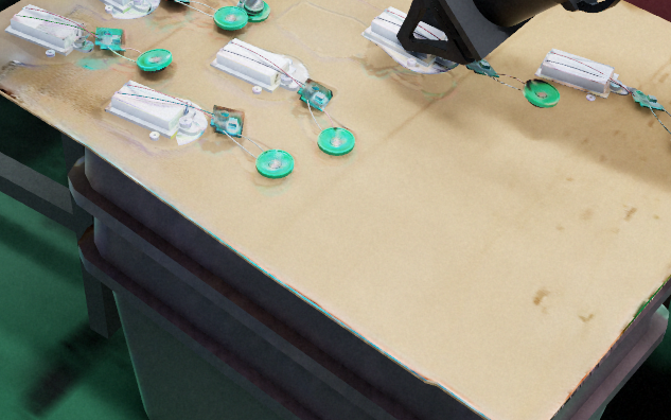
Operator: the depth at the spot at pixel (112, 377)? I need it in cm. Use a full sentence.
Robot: The photo places the spot at pixel (112, 377) at a depth of 147.8 centimeters.
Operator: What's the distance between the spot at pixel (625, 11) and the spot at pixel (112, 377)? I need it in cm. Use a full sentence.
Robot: The straight-line distance between the spot at pixel (625, 11) and the spot at pixel (112, 377) is 78.8 centimeters.
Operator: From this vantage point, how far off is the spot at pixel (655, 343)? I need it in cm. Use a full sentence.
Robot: Along the camera's viewing axis, the spot at pixel (655, 343) is 118.0 centimeters out.
